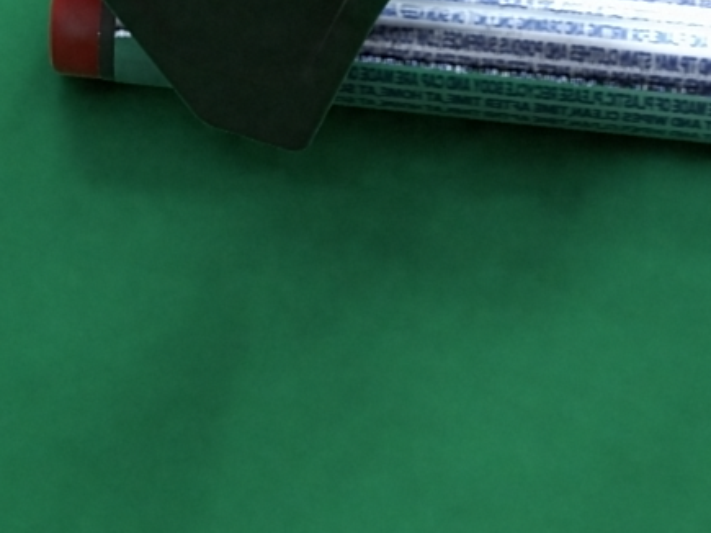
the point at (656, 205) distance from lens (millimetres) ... 631
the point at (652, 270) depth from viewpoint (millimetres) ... 625
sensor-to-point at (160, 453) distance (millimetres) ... 605
